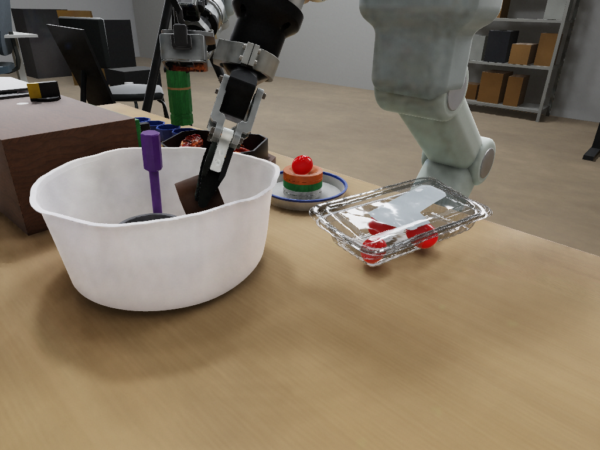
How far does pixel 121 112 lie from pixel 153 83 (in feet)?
1.252

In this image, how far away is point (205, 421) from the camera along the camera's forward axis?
0.285 meters

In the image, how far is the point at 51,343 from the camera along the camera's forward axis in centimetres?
34.8

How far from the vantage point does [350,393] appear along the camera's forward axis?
0.309 meters

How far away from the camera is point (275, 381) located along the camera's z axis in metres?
0.317

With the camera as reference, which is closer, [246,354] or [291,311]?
[246,354]

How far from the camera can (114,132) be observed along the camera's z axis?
543 millimetres

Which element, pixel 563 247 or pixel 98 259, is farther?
pixel 563 247

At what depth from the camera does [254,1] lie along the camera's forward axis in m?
0.383

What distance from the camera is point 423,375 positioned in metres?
0.326

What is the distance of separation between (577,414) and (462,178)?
1160mm

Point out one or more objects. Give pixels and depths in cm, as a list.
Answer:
- pusher (156,164): 46.3 cm
- clear plastic tray (367,217): 47.0 cm
- green octagonal cylinder (177,80): 78.4 cm

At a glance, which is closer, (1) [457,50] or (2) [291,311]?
(2) [291,311]

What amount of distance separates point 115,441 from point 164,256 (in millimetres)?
137

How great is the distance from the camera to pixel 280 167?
2.437 ft

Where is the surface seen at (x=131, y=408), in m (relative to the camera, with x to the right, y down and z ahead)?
(-0.112, 0.122, 0.294)

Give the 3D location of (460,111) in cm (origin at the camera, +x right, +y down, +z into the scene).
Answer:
(42.5, -30.1, 116.6)

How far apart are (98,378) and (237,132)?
0.220 m
